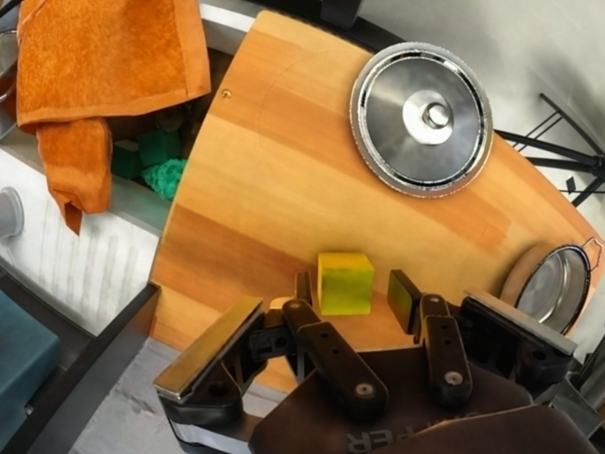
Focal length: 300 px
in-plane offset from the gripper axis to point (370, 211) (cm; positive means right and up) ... (1.6, 3.7)
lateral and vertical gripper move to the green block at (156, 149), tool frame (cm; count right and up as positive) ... (-15.5, 8.1)
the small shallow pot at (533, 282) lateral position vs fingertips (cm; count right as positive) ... 16.9
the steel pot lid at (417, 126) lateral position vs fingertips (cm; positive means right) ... 4.3
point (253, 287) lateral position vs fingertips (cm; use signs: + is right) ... -5.9
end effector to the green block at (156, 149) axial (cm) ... 9.5
